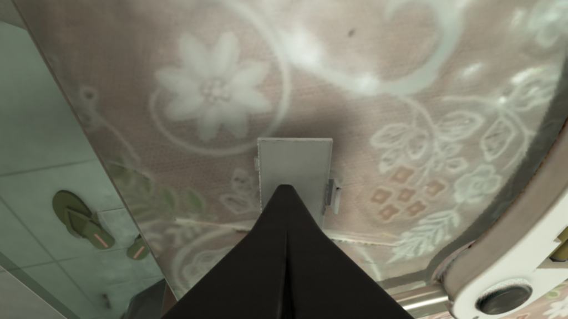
The distance from the camera to the spot at x=542, y=193 is 115 mm.
Looking at the spot at x=486, y=265 and the spot at x=302, y=205, the camera sits closer to the spot at x=302, y=205.
The range from the camera to the spot at x=298, y=180 is 101 mm.
Going straight from the spot at x=486, y=265 to the spot at x=515, y=219 covers 23 mm.
The picture puts the spot at x=475, y=290 at a depth of 137 mm.
